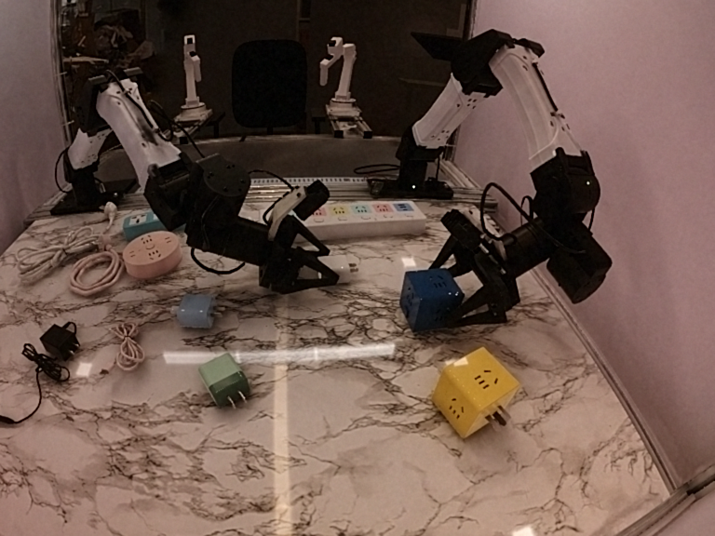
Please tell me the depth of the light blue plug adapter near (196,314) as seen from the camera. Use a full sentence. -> The estimated depth of the light blue plug adapter near (196,314) from the camera is 0.399 meters.
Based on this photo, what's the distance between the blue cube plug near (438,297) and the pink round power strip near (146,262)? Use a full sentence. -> Taking depth into account, the blue cube plug near (438,297) and the pink round power strip near (146,262) are 0.425 meters apart.
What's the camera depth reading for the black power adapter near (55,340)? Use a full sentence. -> Looking through the camera, the black power adapter near (55,340) is about 0.325 meters away.
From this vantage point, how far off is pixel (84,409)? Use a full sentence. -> The distance from the camera to pixel (84,409) is 0.289 meters.
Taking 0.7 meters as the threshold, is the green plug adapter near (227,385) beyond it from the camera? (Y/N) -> N
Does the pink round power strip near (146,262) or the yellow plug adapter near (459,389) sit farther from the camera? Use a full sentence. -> Comparing the yellow plug adapter near (459,389) and the pink round power strip near (146,262), the more distant object is the pink round power strip.
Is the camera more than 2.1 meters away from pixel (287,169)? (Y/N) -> N
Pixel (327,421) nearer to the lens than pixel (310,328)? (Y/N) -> Y
